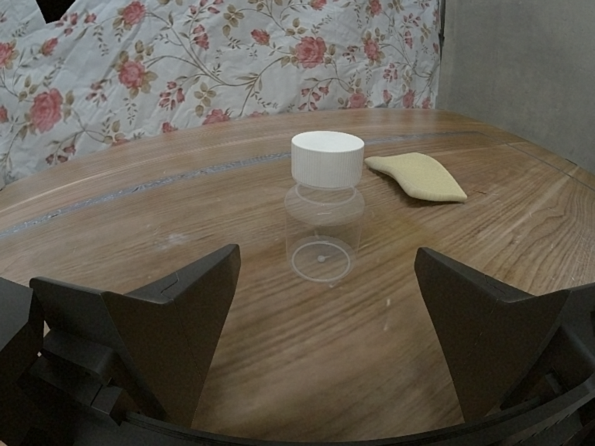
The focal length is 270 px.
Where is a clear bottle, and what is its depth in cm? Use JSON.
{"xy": [325, 240], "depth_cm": 13.9}
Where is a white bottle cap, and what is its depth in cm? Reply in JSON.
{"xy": [333, 152], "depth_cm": 11.7}
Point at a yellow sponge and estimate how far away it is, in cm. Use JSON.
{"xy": [441, 187], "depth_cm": 24.8}
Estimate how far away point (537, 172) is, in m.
0.35
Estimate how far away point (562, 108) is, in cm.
45.7
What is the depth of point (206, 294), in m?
0.08
